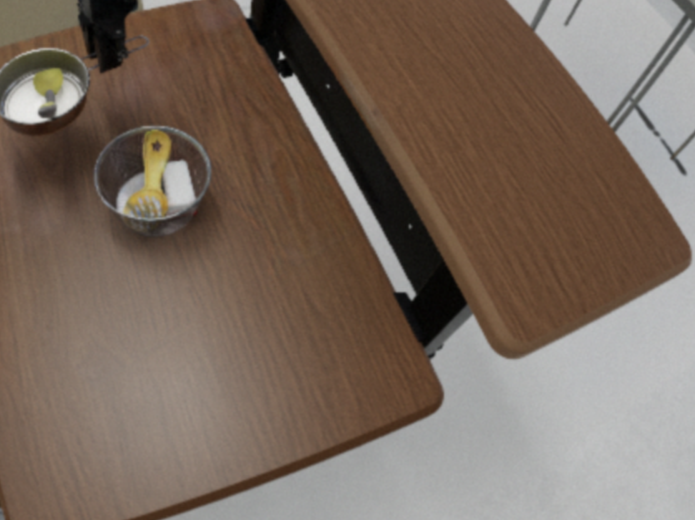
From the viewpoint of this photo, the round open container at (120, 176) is 0.56 m away.
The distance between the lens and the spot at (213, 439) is 0.48 m.
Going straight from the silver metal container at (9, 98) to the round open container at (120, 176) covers 0.15 m.
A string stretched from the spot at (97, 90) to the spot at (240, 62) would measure 0.18 m.
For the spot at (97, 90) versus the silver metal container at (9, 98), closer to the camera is the silver metal container at (9, 98).
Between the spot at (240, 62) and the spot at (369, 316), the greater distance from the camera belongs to the spot at (240, 62).
